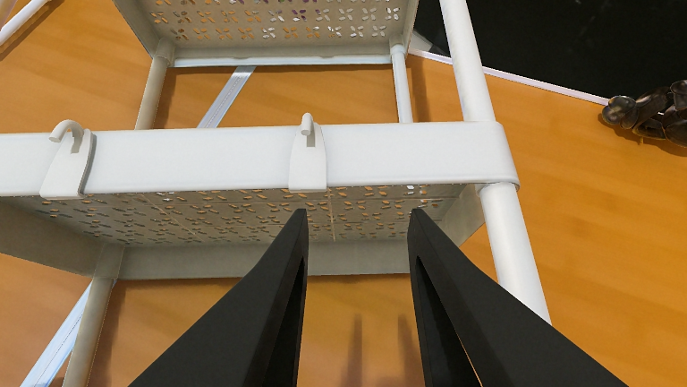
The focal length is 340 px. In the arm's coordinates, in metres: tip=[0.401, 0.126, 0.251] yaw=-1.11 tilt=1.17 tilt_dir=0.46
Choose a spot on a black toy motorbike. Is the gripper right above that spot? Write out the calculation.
Black toy motorbike: at (631, 109)
Going straight down, the gripper lands at: (351, 302)
Error right in the picture ≈ 0.309 m
Error up in the picture ≈ 0.198 m
Picture right, in the arm's axes = (cos(yaw), sin(yaw)) = (cos(-1.11), sin(-1.11)) = (0.445, -0.896)
Picture up, in the arm's axes = (-sin(yaw), cos(yaw)) = (0.896, 0.445)
Move = error right * picture right + error up * picture up = 0.309 * (0.445, -0.896) + 0.198 * (0.896, 0.445) = (0.315, -0.189) m
New position = tip + move = (0.401, 0.126) + (0.315, -0.189) = (0.716, -0.063) m
Distance to move = sqrt(0.315^2 + (-0.189)^2) = 0.367 m
Lined up (within 0.02 m)? 0.367 >= 0.02, so no
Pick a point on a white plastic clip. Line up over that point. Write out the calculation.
White plastic clip: at (309, 164)
Going straight down, the gripper lands at: (351, 302)
Error right in the picture ≈ -0.021 m
Error up in the picture ≈ 0.037 m
Picture right, in the arm's axes = (cos(yaw), sin(yaw)) = (cos(-1.11), sin(-1.11)) = (0.445, -0.896)
Picture up, in the arm's axes = (-sin(yaw), cos(yaw)) = (0.896, 0.445)
Move = error right * picture right + error up * picture up = -0.021 * (0.445, -0.896) + 0.037 * (0.896, 0.445) = (0.024, 0.035) m
New position = tip + move = (0.401, 0.126) + (0.024, 0.035) = (0.425, 0.161) m
Distance to move = sqrt(0.024^2 + 0.035^2) = 0.042 m
Lined up before the move (within 0.02 m)? 0.042 >= 0.02, so no
